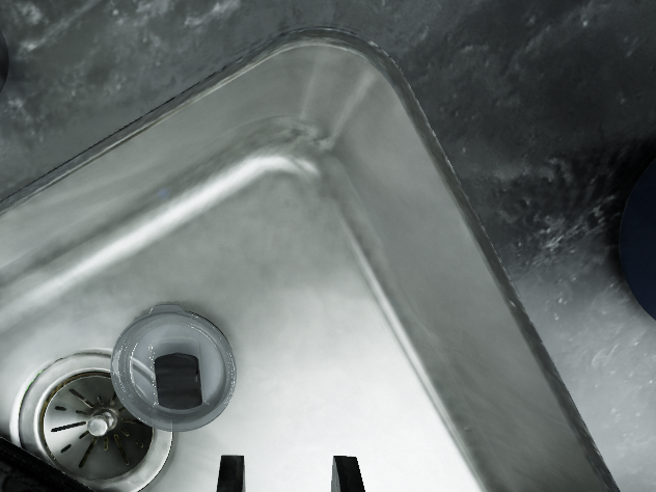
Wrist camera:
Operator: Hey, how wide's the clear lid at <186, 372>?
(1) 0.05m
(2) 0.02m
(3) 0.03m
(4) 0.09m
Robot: (4)
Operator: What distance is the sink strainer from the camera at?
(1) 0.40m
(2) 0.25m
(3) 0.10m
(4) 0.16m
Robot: (1)
